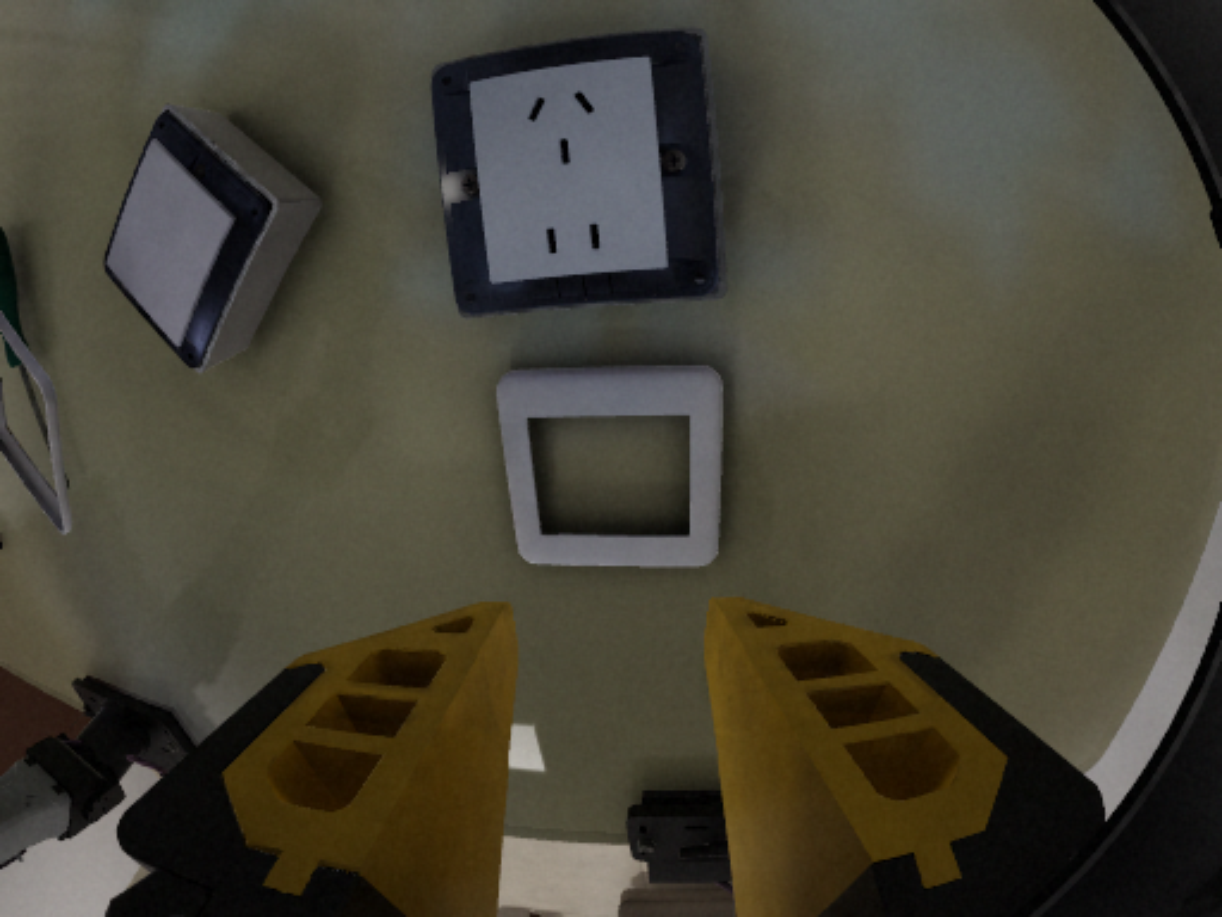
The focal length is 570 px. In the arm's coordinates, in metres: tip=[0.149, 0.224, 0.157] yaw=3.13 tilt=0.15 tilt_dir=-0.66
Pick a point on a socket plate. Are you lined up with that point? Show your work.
Socket plate: at (538, 206)
Spot straight below the gripper: (646, 401)
Error right in the picture: about -0.030 m
Error up in the picture: about 0.071 m
Picture right, in the arm's axes = (cos(yaw), sin(yaw)) = (cos(3.13), sin(3.13)) = (-1.000, 0.012)
Picture up, in the arm's axes = (-sin(yaw), cos(yaw)) = (-0.012, -1.000)
Move = error right * picture right + error up * picture up = -0.030 * (-1.000, 0.012) + 0.071 * (-0.012, -1.000) = (0.029, -0.071) m
New position = tip + move = (0.149, 0.224) + (0.029, -0.071) = (0.178, 0.153) m
Distance to move = sqrt(0.029^2 + (-0.071)^2) = 0.077 m
Lined up (within 0.02 m)? 0.077 >= 0.02, so no
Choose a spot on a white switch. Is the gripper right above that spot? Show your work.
White switch: at (227, 251)
Spot straight below the gripper: (646, 401)
Error right in the picture: about -0.154 m
Error up in the picture: about 0.070 m
Picture right, in the arm's axes = (cos(yaw), sin(yaw)) = (cos(3.13), sin(3.13)) = (-1.000, 0.012)
Picture up, in the arm's axes = (-sin(yaw), cos(yaw)) = (-0.012, -1.000)
Move = error right * picture right + error up * picture up = -0.154 * (-1.000, 0.012) + 0.070 * (-0.012, -1.000) = (0.153, -0.072) m
New position = tip + move = (0.149, 0.224) + (0.153, -0.072) = (0.302, 0.152) m
Distance to move = sqrt(0.153^2 + (-0.072)^2) = 0.169 m
Lined up (within 0.02 m)? 0.169 >= 0.02, so no
